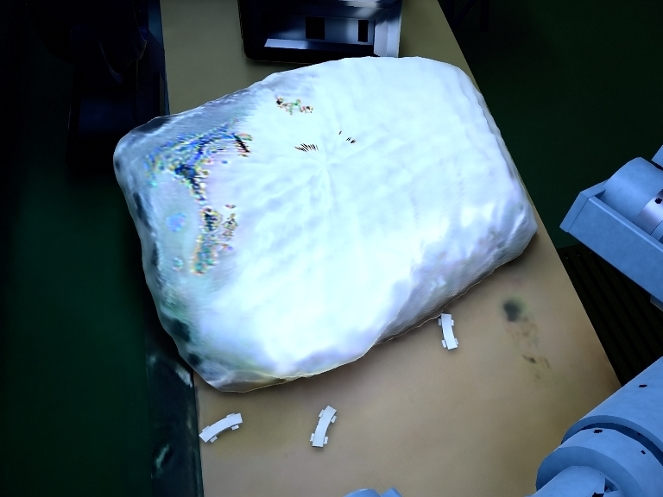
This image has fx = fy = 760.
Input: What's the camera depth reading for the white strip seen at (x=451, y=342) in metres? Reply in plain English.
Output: The distance between the lens and the white strip seen at (x=451, y=342) is 0.725 m.
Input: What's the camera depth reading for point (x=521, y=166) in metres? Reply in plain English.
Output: The distance between the lens and point (x=521, y=166) is 1.904 m.
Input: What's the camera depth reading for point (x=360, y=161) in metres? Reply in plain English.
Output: The distance between the lens and point (x=360, y=161) is 0.716 m.
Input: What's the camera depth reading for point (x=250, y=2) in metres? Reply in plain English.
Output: The distance between the lens and point (x=250, y=2) is 0.907 m.
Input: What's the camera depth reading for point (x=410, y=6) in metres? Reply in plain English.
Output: The distance between the lens and point (x=410, y=6) is 1.063 m.
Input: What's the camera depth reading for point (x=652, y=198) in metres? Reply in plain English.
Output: The distance between the lens and point (x=652, y=198) is 0.462 m.
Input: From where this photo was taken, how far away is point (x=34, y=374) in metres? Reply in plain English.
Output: The image puts point (x=34, y=374) at a depth of 0.736 m.
